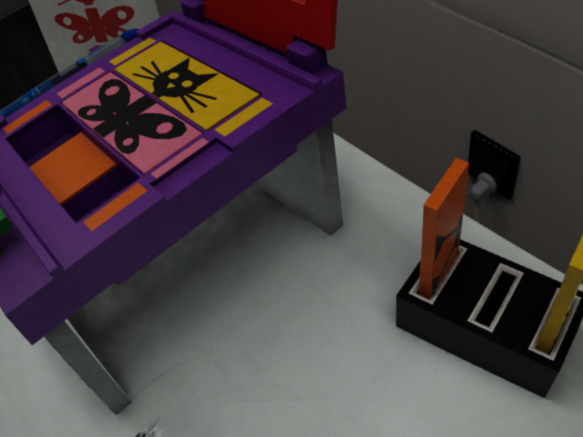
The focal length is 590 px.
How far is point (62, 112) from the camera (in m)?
0.307
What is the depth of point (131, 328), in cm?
34.0
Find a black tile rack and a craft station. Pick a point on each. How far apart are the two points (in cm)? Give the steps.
Black tile rack: at (485, 290), depth ~ 29.0 cm
Craft station: at (19, 180), depth ~ 26.5 cm
Offset across the image ~ 23.9 cm
Depth offset = 29.0 - 26.5 = 2.5 cm
Distance = sqrt(offset across the image**2 + depth offset**2) = sqrt(23.9**2 + 2.5**2) = 24.0 cm
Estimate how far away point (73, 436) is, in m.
0.293
